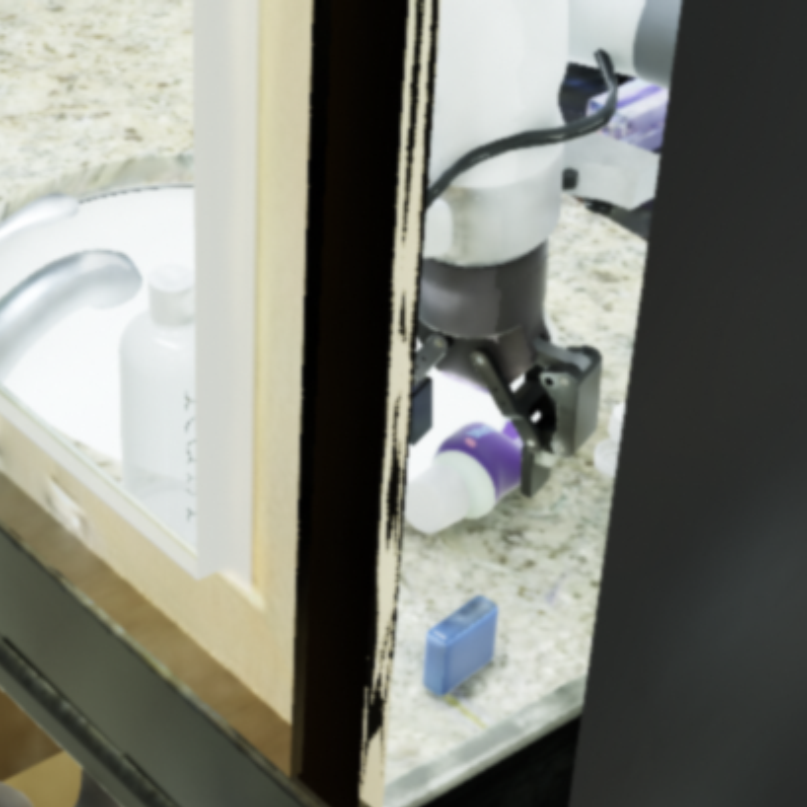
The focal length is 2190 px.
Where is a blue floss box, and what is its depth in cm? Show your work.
Pixel: (448, 658)
Endpoints: (422, 673), (496, 617)
Size in the image = √((496 − 422)² + (673 − 617)²) = 93 px
True size ≈ 4.8 cm
Distance = focal length × true size / size in the image = 2190 × 4.8 / 93 = 113.0 cm
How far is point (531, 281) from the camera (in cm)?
111.7
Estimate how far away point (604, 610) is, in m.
0.74
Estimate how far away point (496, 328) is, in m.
1.12
